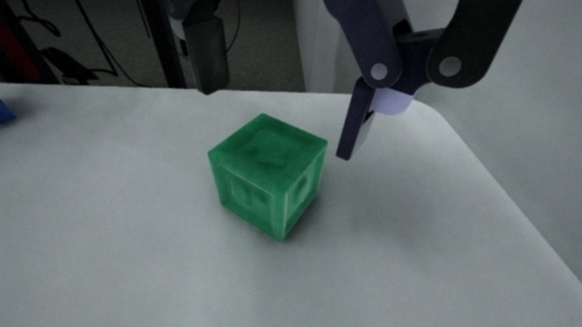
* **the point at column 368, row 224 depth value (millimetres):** 175
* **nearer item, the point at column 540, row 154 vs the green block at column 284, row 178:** green block at column 284, row 178
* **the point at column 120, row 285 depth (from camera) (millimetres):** 138
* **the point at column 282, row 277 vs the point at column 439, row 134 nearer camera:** point at column 282, row 277
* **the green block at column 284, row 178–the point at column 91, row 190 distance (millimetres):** 157
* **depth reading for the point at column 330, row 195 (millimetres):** 192
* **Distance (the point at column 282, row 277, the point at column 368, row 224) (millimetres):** 73
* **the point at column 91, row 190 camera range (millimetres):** 183
